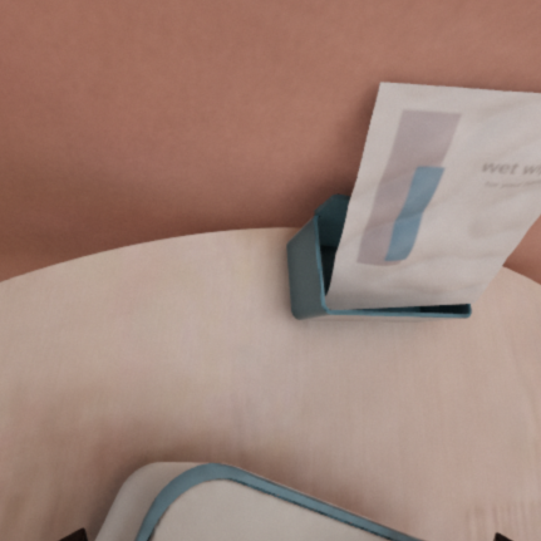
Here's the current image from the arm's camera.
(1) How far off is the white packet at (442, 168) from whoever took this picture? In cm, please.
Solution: About 14.5 centimetres.
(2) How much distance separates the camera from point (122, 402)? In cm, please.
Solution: 15.9 centimetres, roughly.
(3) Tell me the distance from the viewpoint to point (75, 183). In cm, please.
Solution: Somewhere near 17.9 centimetres.
